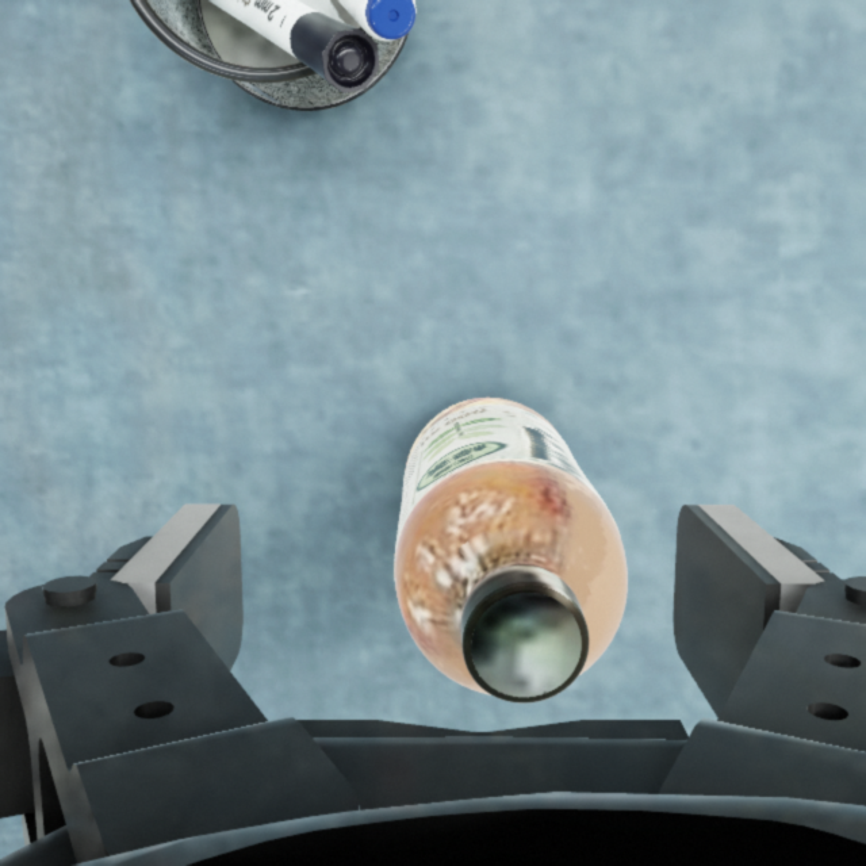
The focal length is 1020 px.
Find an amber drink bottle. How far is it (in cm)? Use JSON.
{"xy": [506, 481], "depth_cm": 26.9}
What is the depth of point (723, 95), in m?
0.39
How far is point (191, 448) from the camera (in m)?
0.42
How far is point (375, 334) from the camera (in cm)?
41.0
